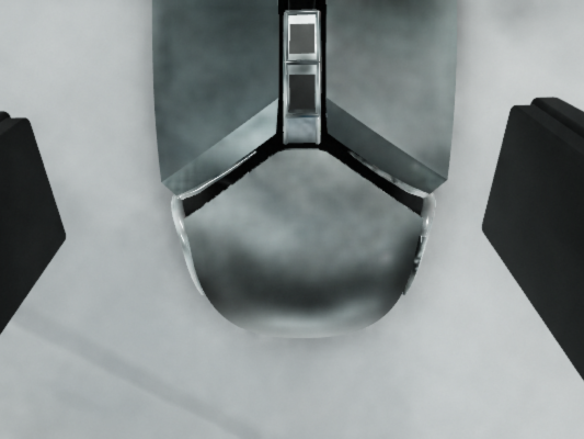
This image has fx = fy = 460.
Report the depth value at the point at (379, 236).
102 mm
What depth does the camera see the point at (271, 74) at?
90 mm
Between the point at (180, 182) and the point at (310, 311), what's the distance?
44 mm
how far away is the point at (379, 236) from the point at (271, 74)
41 mm
